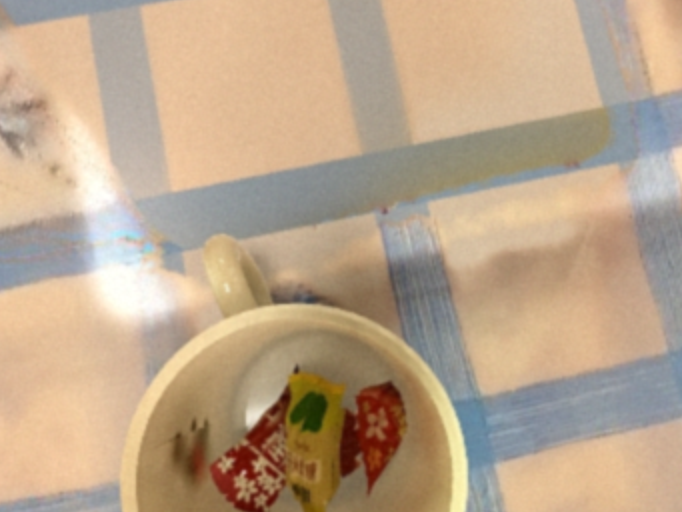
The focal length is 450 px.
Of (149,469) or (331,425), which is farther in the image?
(331,425)

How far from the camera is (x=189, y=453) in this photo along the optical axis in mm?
133

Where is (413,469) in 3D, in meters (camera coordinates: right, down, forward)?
(0.025, 0.072, 0.145)

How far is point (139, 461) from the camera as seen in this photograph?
103 mm

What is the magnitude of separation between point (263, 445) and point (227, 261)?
0.073 metres

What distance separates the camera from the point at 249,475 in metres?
0.150

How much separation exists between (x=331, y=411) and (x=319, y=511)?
3.3 cm

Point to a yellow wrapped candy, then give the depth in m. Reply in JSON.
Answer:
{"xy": [307, 407], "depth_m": 0.152}

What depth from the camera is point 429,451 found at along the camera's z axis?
12.8cm

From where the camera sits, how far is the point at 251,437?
0.156 metres

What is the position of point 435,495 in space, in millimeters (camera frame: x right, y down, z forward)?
(25, 63, 113)

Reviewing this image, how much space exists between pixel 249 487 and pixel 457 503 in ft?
0.270

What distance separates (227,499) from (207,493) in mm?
12

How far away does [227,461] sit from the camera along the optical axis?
14.9 cm

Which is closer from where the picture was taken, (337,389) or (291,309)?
(291,309)

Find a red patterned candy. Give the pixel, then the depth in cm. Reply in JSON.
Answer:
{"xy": [257, 487], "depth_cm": 15.1}

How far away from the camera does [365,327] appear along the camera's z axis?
0.105 meters

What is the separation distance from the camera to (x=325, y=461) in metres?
0.141

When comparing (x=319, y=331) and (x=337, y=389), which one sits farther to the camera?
(x=319, y=331)
